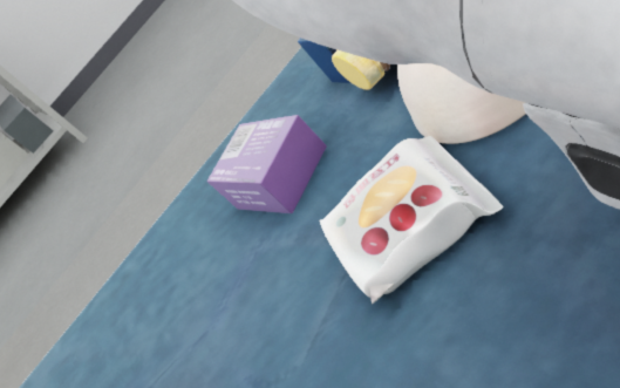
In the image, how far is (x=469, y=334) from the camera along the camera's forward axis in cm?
39.5

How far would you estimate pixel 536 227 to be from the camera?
0.41m

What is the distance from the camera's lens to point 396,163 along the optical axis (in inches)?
18.58

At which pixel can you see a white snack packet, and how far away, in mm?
(380, 235), 443 mm

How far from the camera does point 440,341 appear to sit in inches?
15.90

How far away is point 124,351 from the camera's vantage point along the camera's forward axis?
592 millimetres

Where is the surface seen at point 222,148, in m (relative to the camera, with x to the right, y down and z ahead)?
(-0.083, -0.043, 0.703)

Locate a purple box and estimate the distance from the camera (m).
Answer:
(293,151), 0.566 m

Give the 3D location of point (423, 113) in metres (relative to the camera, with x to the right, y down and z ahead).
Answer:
(0.075, -0.054, 0.494)

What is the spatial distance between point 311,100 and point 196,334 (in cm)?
23.0

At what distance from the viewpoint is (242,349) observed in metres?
0.50

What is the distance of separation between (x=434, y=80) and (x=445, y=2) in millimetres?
273

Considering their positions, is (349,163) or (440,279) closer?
(440,279)

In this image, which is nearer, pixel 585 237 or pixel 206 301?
pixel 585 237

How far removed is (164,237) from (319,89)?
190 millimetres

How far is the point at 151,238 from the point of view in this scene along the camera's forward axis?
0.68 metres

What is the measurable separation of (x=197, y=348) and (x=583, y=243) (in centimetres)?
28.0

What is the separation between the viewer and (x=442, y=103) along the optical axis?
47.7 centimetres

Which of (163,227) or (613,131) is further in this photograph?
(163,227)
